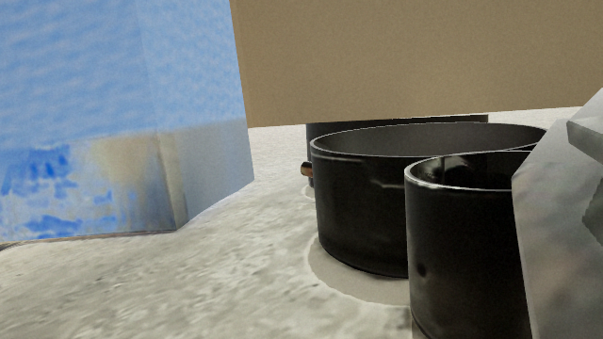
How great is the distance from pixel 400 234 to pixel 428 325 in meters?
0.120

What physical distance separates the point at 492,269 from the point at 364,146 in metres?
0.454

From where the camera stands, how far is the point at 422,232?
32.9 centimetres

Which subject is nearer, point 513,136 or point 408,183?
point 408,183

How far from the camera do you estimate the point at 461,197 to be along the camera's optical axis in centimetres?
29.1

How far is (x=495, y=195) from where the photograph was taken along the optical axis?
27.7cm

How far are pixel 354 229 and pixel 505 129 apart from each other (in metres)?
0.327

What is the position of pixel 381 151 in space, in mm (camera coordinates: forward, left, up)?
(739, -148, 34)

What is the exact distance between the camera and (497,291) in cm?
29.0

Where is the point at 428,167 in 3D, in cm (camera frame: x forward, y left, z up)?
(40.8, -13.0, 0.2)

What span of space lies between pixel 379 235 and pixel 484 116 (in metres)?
0.499

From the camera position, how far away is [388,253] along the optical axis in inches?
17.94

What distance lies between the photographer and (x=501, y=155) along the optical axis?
0.410m

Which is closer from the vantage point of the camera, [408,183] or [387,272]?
[408,183]

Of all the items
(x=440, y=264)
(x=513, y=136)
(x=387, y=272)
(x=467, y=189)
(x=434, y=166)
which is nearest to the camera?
(x=467, y=189)

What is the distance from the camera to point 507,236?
0.916 ft

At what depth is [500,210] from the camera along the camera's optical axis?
27.8 centimetres

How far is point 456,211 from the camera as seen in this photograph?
0.970 ft

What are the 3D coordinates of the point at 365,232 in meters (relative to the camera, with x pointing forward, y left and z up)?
(0.470, -0.075, -0.074)

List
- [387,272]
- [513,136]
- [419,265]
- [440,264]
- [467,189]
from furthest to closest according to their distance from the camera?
[513,136] → [387,272] → [419,265] → [440,264] → [467,189]

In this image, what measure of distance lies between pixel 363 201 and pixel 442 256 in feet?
0.520

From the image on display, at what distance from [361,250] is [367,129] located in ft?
0.995

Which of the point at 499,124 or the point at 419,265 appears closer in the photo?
the point at 419,265
